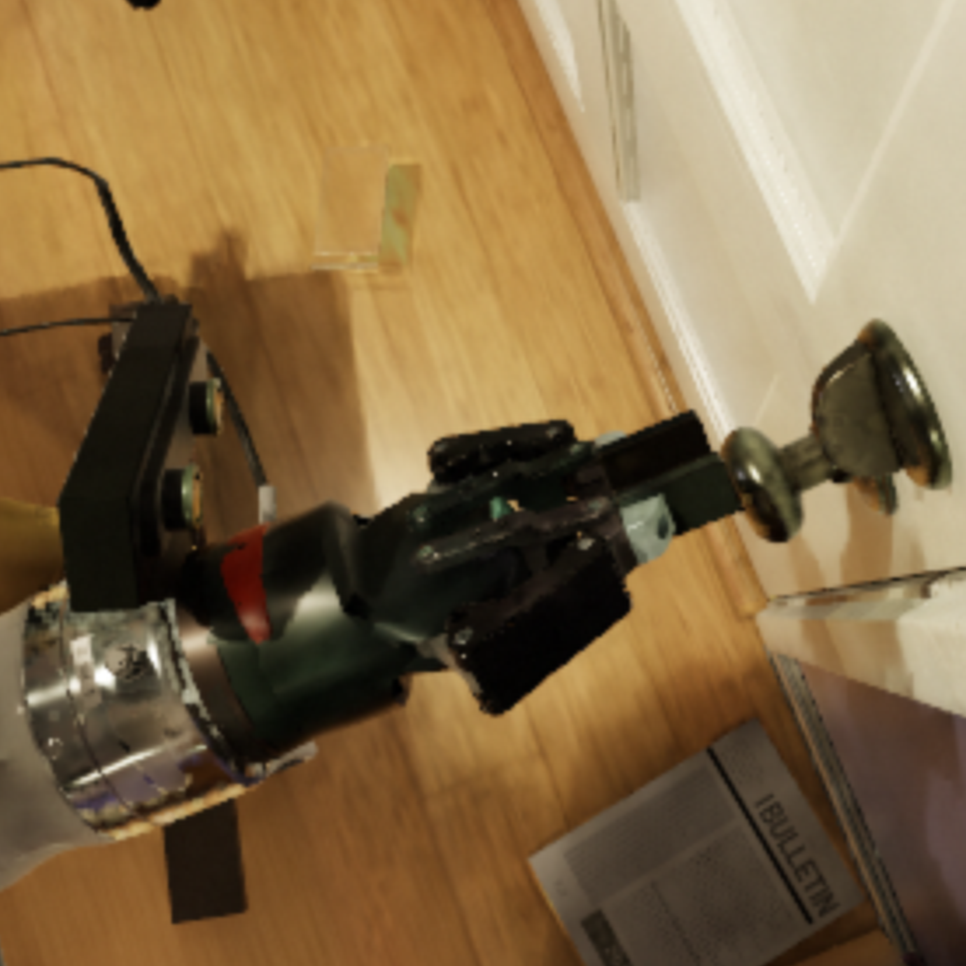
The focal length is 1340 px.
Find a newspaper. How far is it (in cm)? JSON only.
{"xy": [757, 869], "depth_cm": 139.5}
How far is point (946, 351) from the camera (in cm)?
39.6
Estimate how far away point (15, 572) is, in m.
1.003
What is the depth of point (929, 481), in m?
0.451
